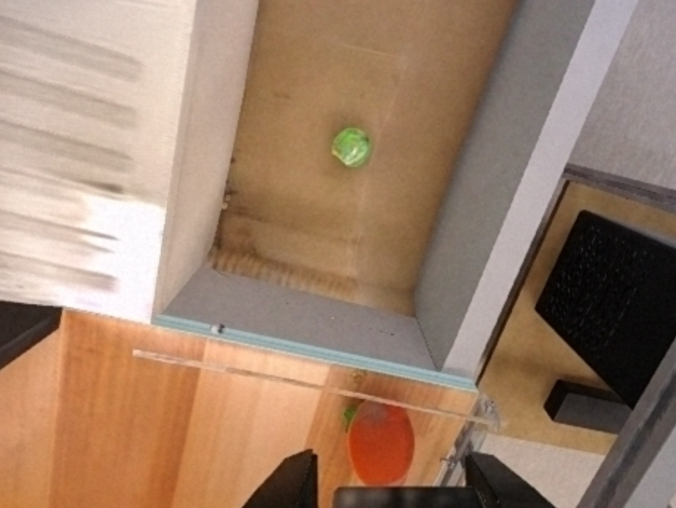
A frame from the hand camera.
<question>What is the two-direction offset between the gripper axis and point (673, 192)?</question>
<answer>Roughly 10.3 inches to the right and 4.9 inches up.</answer>
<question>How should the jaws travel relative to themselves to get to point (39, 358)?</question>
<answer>Move the gripper 6.4 inches to the left, 1.1 inches up and 2.1 inches forward.</answer>
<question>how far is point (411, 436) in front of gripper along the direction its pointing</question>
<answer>1.9 inches or so.</answer>
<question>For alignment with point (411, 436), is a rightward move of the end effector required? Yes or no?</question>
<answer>Yes</answer>
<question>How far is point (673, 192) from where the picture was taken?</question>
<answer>Estimated at 14.7 inches.</answer>
